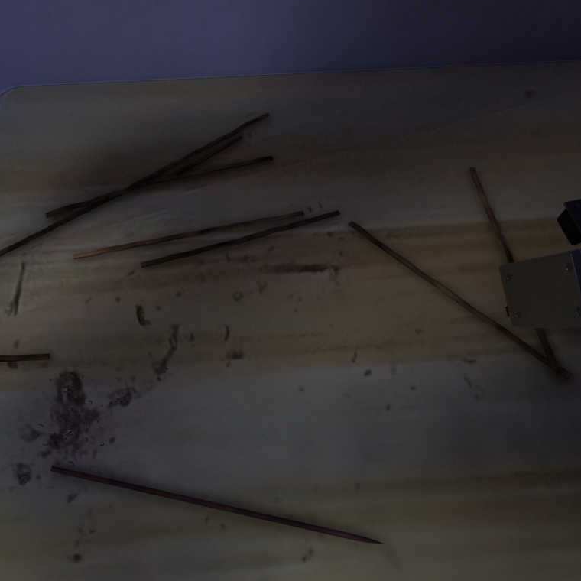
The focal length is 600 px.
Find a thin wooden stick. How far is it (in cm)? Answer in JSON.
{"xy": [129, 486], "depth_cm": 39.0}
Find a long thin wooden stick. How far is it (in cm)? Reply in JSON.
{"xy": [495, 326], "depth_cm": 47.4}
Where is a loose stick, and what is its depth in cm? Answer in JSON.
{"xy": [34, 236], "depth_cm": 54.1}
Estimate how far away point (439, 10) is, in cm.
69.2
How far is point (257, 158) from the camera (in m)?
0.61
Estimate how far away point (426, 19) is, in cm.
70.0
